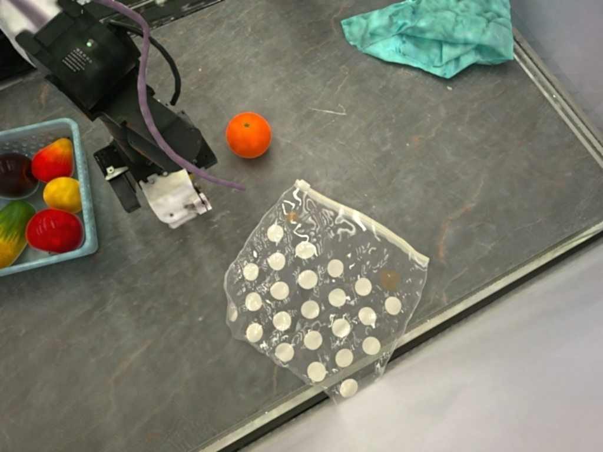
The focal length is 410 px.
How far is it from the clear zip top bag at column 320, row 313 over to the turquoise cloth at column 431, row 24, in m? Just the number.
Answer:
0.557
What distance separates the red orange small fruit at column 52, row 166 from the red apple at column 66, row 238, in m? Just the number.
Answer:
0.127
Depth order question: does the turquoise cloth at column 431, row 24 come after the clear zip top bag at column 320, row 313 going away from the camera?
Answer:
Yes
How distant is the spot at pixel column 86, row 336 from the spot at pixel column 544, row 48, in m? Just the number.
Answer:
0.994
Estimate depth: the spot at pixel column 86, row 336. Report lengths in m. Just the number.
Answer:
0.645
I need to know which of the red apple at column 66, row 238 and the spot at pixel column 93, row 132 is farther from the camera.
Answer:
spot at pixel column 93, row 132
